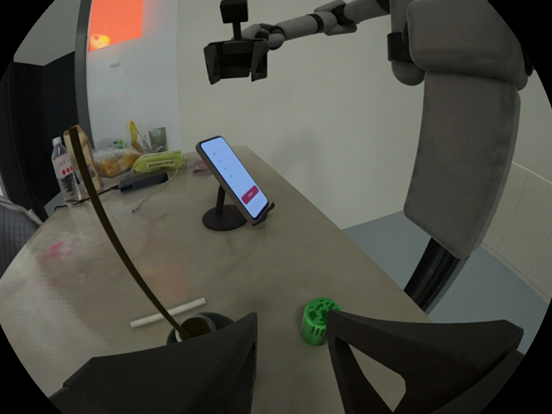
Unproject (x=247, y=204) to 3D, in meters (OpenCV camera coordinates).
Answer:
(-0.048, -0.003, 0.343)

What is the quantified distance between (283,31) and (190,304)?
21.69 inches

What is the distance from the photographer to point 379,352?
0.039 m

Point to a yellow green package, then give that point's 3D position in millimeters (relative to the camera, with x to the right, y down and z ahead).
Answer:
[174, 160], at (-346, -157, 627)

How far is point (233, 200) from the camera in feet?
1.083

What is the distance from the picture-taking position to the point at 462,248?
21.7 cm

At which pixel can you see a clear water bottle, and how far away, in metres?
[59,153], 0.356 metres

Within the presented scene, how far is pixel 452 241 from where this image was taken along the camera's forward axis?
236 mm

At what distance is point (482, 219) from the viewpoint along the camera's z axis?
18.5 cm

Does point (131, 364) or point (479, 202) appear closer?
point (131, 364)

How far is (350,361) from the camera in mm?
61

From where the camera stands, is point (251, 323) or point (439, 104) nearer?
point (251, 323)

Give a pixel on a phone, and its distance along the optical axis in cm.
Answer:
(218,164), 32.5 cm

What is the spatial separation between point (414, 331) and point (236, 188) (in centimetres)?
32.3

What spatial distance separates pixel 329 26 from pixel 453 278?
749 millimetres

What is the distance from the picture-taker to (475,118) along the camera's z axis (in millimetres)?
163

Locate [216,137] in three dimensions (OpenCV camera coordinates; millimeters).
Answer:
(-109, -127, 350)

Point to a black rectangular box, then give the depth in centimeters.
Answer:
(155,178), 55.9 centimeters

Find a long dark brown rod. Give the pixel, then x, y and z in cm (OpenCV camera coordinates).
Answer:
[78, 149], at (-6.7, -1.9, 4.4)

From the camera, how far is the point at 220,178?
318 millimetres

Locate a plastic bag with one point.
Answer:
(113, 158)

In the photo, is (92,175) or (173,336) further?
(92,175)

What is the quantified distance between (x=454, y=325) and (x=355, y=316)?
0.126 feet
